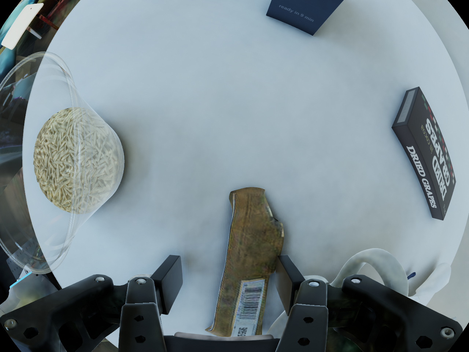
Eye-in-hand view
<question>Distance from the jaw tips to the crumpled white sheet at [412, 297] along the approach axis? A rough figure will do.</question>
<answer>Roughly 0.03m.</answer>
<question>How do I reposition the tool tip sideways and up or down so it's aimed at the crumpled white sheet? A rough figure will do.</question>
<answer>0.25m to the right and 0.11m down.</answer>
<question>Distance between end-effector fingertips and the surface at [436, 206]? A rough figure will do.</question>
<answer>Roughly 0.25m.</answer>
